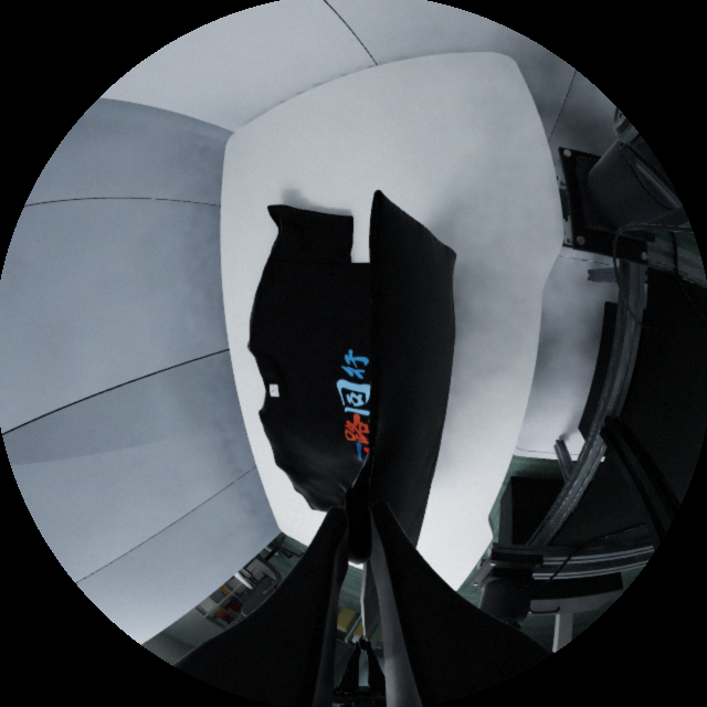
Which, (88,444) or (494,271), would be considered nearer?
(494,271)

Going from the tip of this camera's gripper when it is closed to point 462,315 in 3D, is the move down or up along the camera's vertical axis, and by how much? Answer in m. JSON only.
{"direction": "up", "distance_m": 0.110}

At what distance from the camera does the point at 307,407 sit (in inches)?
17.18

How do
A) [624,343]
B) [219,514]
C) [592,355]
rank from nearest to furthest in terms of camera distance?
[624,343], [592,355], [219,514]

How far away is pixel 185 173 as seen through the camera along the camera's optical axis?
0.391 metres

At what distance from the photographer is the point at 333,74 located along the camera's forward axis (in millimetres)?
267

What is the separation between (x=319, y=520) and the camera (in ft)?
1.820

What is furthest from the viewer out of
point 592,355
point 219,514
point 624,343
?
point 219,514

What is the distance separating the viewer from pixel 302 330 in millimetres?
405

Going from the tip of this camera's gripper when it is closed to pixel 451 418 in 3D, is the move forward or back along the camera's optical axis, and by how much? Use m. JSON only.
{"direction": "forward", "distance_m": 0.254}

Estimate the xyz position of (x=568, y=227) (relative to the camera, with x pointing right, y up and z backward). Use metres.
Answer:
(0.238, 0.140, -0.176)

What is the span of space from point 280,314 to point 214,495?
0.589 m

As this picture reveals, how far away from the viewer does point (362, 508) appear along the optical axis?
0.223 feet

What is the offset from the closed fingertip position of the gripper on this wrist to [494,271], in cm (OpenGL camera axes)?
(16.8, 16.2, -18.1)

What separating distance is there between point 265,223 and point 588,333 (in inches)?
33.17

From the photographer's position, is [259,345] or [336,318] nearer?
[336,318]

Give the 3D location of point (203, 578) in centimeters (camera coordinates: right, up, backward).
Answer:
(-49.5, -74.4, -47.1)

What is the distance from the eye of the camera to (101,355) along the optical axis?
1.050ft

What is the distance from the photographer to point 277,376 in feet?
1.471

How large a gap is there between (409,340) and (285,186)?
415mm

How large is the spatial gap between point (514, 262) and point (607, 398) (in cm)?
24.0

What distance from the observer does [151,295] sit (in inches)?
16.25

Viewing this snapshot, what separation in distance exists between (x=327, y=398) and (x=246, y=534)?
2.303ft

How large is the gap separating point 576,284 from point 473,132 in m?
0.530

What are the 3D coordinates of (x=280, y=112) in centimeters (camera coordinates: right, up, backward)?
(-14.5, 47.5, -30.9)

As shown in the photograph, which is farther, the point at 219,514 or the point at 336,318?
the point at 219,514

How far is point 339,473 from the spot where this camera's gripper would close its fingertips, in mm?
424
